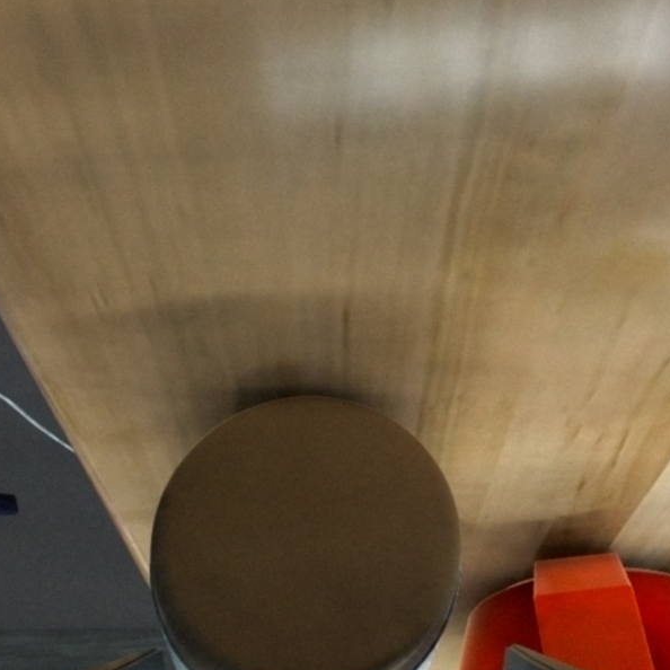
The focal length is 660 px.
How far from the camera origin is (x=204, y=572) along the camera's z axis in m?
0.14

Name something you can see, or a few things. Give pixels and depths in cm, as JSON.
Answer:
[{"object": "cylinder", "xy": [331, 517], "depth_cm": 14.9}]

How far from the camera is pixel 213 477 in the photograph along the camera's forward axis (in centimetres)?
15.4

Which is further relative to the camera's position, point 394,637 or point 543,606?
point 543,606

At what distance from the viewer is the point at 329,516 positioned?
0.488 ft

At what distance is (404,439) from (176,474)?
53 millimetres

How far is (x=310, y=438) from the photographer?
6.36 inches

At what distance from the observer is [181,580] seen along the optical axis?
0.14 meters

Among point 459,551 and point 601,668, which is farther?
point 601,668

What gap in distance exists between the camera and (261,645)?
0.431ft

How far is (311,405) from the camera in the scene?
16.8 centimetres

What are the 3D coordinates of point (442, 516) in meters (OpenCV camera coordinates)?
(0.024, 0.040, 0.149)

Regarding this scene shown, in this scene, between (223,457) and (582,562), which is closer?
(223,457)

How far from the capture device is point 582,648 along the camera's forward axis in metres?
0.20

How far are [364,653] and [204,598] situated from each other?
33 millimetres

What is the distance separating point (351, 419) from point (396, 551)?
3.4 cm

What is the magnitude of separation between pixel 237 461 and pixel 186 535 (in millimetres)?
19

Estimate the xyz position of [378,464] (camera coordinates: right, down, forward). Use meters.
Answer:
(0.011, 0.030, 0.157)
